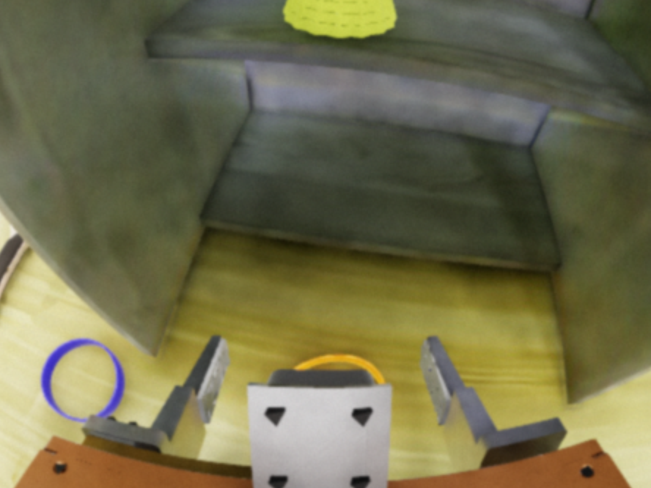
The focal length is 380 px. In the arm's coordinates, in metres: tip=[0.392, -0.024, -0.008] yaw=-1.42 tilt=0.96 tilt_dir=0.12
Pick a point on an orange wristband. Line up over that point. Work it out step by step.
Orange wristband: pixel (313, 361)
Going straight down, the gripper lands at: (320, 392)
Error right in the picture ≈ -0.005 m
Error up in the picture ≈ 0.019 m
Picture right, in the arm's axes = (cos(yaw), sin(yaw)) = (cos(-1.42), sin(-1.42)) = (0.150, -0.989)
Picture up, in the arm's axes = (-sin(yaw), cos(yaw)) = (0.989, 0.150)
Move = error right · picture right + error up · picture up = -0.005 · (0.150, -0.989) + 0.019 · (0.989, 0.150) = (0.018, 0.008) m
Target = tip + move = (0.392, -0.024) + (0.018, 0.008) = (0.410, -0.016) m
Distance to move = √(0.018² + 0.008²) = 0.01970 m
Lined up already (within 0.02 m)? 0.01970 < 0.02, so yes
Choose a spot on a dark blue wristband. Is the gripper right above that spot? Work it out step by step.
Dark blue wristband: pixel (75, 343)
Going straight down, the gripper lands at: (320, 392)
Error right in the picture ≈ -0.182 m
Error up in the picture ≈ 0.013 m
Picture right, in the arm's axes = (cos(yaw), sin(yaw)) = (cos(-1.42), sin(-1.42)) = (0.150, -0.989)
Picture up, in the arm's axes = (-sin(yaw), cos(yaw)) = (0.989, 0.150)
Move = error right · picture right + error up · picture up = -0.182 · (0.150, -0.989) + 0.013 · (0.989, 0.150) = (-0.014, 0.182) m
Target = tip + move = (0.392, -0.024) + (-0.014, 0.182) = (0.378, 0.158) m
Distance to move = √((-0.014)² + 0.182²) = 0.183 m
Lined up (within 0.02 m)? 0.183 ≥ 0.02, so no
